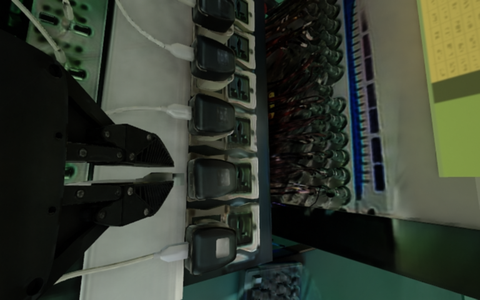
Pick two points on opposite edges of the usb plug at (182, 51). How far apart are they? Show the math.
Real size ≈ 3.2 cm
Edge pixels: (164, 46), (194, 55)
Apparent size = sqrt((194 - 164)^2 + (55 - 46)^2) = 31 px
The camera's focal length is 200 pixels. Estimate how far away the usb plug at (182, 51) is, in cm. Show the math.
Distance from the camera = focal length * real size / apparent size = 200 * 3.2 / 31 = 20.6 cm
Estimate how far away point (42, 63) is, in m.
0.064
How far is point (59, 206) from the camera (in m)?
0.068
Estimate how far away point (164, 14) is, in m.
0.270
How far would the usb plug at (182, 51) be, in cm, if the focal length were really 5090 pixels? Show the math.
Distance from the camera = focal length * real size / apparent size = 5090 * 3.2 / 31 = 525.4 cm
